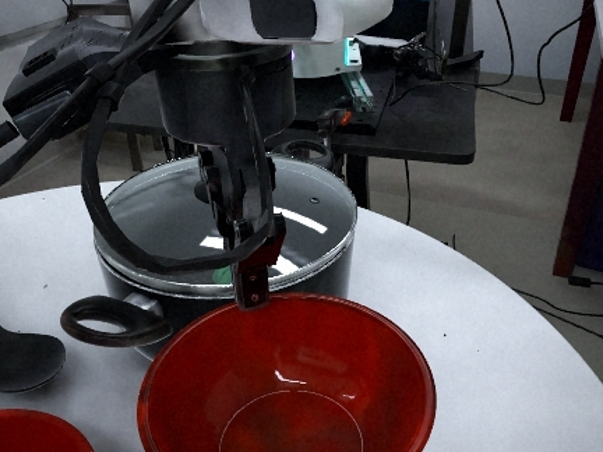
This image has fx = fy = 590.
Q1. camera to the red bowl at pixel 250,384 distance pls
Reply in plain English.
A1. It's 15.3 in away.

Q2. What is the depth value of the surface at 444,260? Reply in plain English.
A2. Its depth is about 27.1 in.

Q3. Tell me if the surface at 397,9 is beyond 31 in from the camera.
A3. Yes.

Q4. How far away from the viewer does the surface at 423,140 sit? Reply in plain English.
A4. The depth is 32.9 in.

